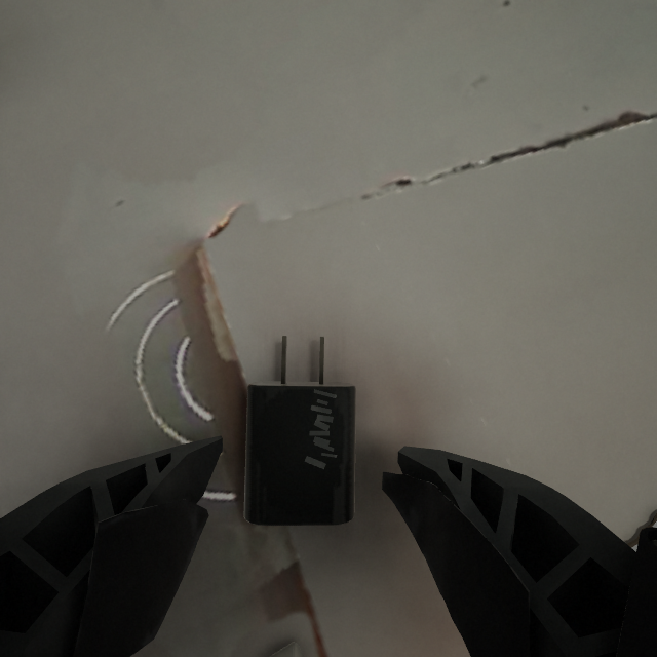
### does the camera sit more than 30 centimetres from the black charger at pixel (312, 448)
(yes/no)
no

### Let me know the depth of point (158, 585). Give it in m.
0.074

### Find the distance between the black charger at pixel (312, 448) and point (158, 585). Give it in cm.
5.7

